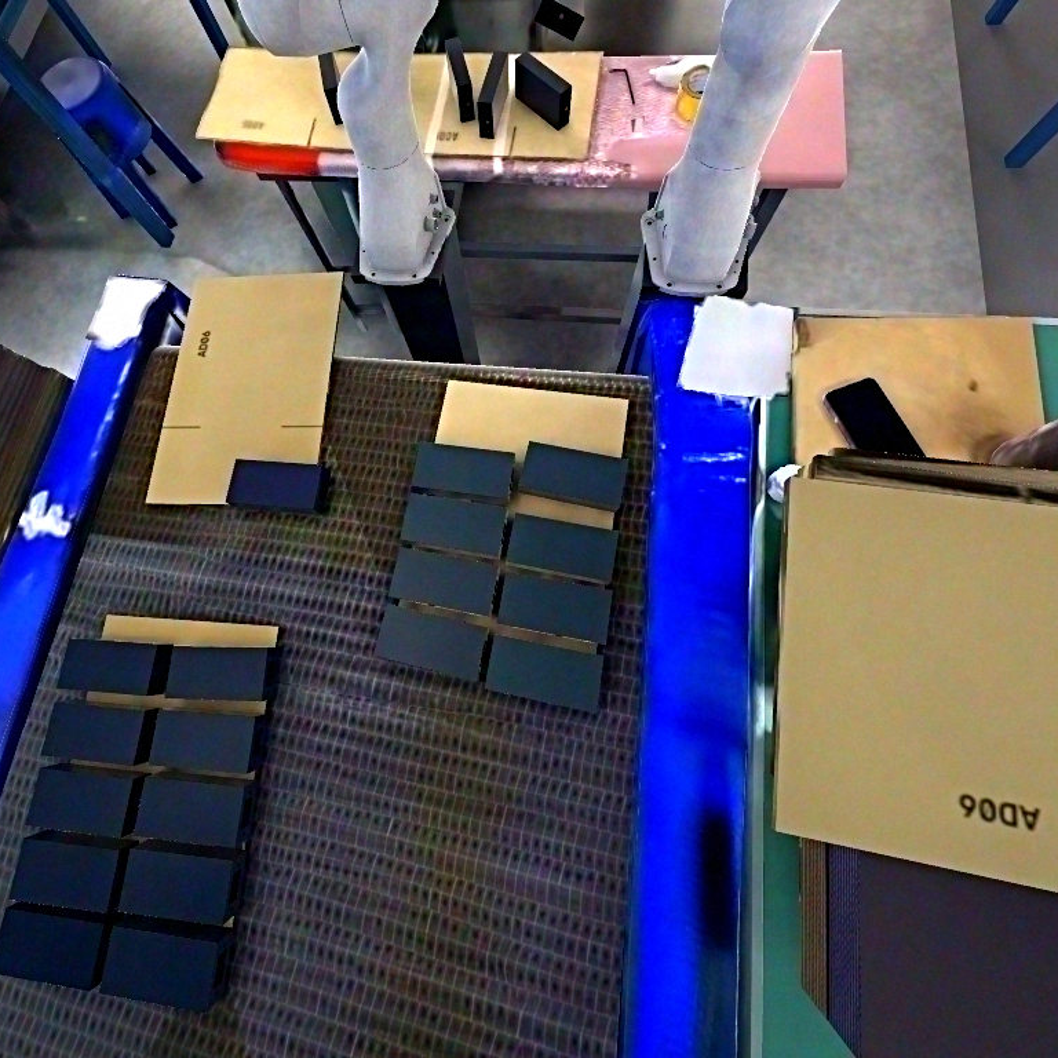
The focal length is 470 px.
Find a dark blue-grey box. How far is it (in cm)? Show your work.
Position in the image: (473, 477)
Opposite edges: (414, 466), (512, 479)
Apparent span = sqrt((512 - 414)**2 + (479 - 466)**2) = 99 px
Real span ~ 15.7 cm
Depth = focal length * real span / apparent span = 470 * 15.7 / 99 = 74.5 cm
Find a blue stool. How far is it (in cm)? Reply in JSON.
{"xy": [113, 126], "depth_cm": 177.4}
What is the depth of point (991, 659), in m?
0.394
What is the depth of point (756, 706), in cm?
62.8
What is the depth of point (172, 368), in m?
0.896
